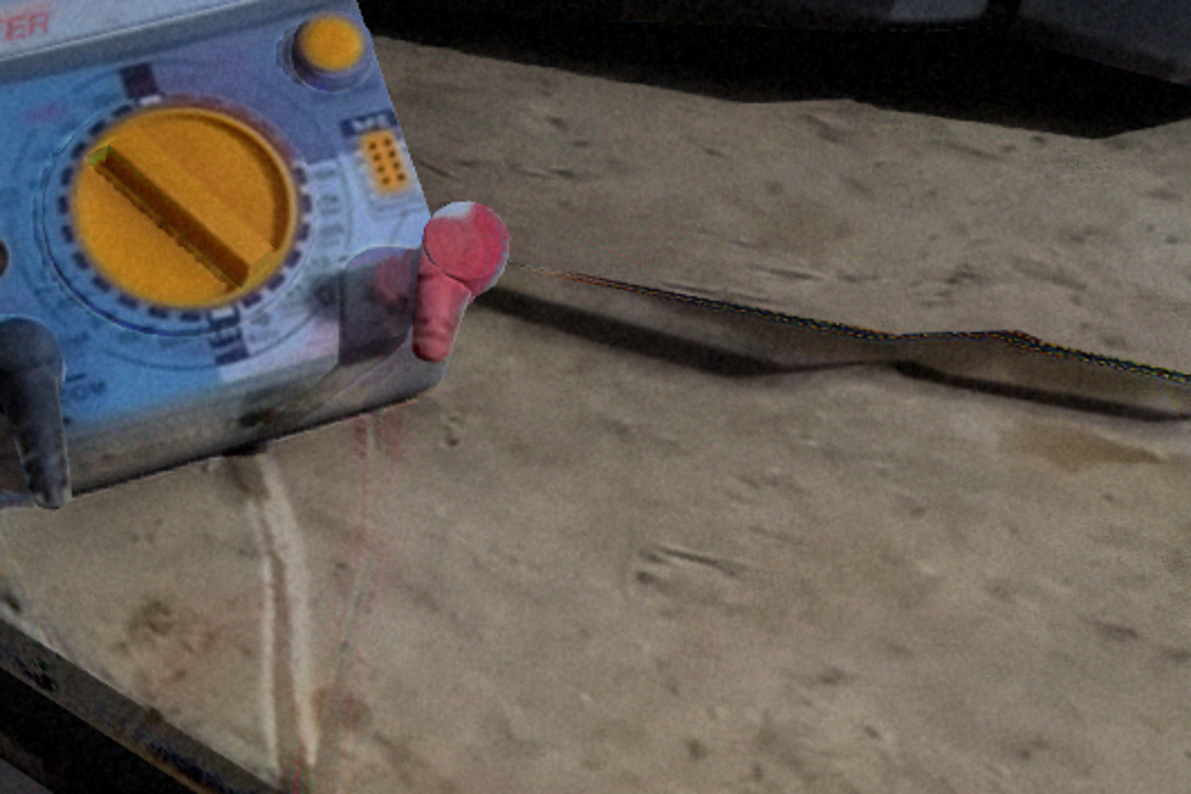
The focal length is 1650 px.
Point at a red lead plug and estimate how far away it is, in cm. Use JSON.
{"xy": [469, 234], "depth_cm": 26.4}
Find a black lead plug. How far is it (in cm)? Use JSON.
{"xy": [21, 364], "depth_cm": 24.5}
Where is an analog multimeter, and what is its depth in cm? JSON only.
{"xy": [88, 84], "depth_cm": 28.5}
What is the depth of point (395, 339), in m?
0.276
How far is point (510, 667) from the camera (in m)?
0.251
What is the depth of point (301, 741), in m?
0.243
